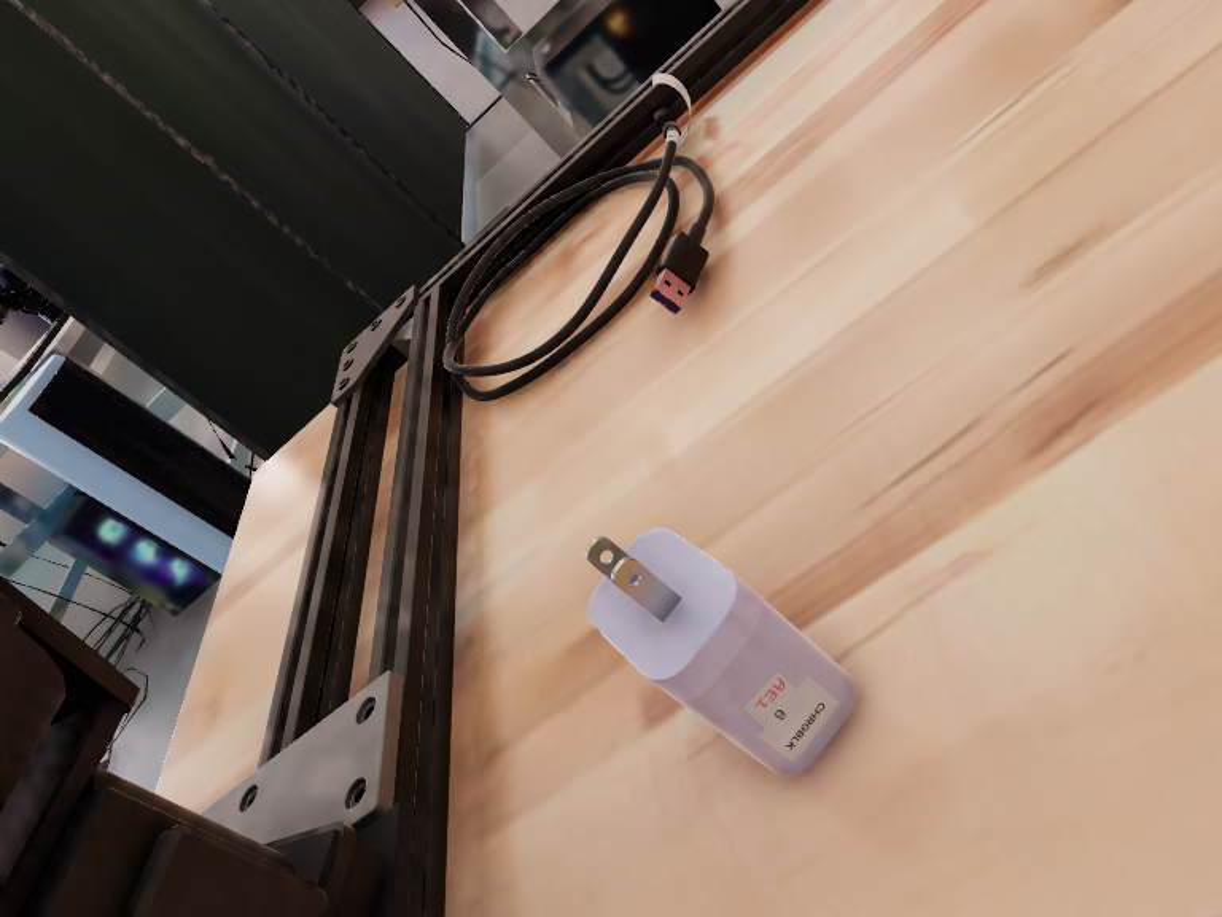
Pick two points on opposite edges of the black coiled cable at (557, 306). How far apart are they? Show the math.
Real size ≈ 14.5 cm
Edges: (470, 397), (696, 162)
Size in the image = √((696 − 470)² + (397 − 162)²) = 326 px
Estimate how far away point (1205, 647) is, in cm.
17.1
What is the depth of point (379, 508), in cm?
46.0
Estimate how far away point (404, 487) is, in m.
0.408
